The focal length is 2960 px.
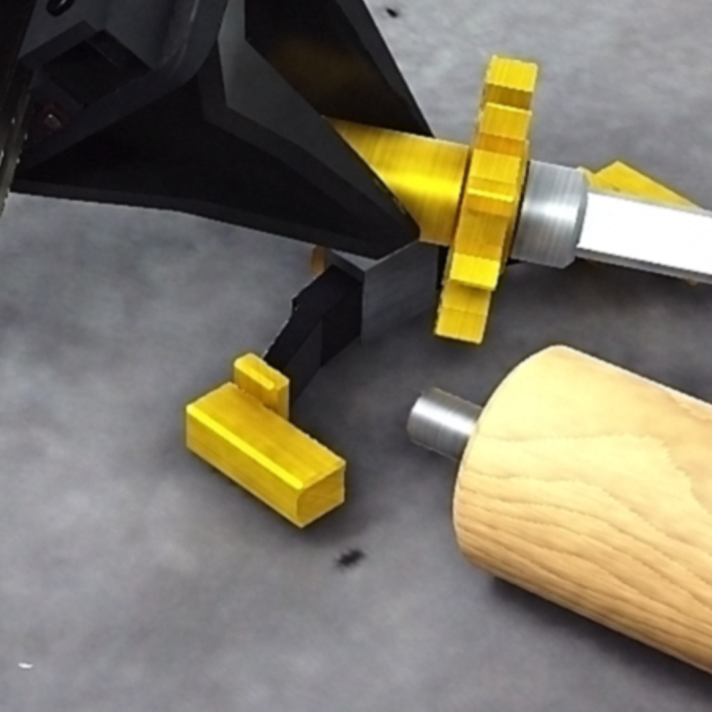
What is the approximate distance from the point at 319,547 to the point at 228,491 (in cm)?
2.1

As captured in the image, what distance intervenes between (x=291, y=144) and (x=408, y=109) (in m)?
0.042

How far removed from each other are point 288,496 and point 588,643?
0.185 ft

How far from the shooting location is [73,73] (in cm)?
44.7

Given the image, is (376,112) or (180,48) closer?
(180,48)

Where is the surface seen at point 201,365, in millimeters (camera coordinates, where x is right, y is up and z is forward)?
(-29, -2, 547)

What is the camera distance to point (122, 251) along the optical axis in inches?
22.59

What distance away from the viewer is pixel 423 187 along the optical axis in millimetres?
509

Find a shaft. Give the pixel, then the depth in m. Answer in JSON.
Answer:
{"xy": [457, 190], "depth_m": 0.509}

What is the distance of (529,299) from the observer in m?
0.566

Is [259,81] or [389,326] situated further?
[389,326]

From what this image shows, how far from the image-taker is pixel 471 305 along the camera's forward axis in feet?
1.672

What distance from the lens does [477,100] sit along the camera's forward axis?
2.034 ft

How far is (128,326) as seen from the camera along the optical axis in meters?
0.555

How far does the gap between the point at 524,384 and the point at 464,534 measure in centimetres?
2.7

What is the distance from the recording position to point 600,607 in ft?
1.559

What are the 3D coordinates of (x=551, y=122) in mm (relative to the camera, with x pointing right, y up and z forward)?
(41, 49, 614)

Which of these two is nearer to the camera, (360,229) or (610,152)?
(360,229)
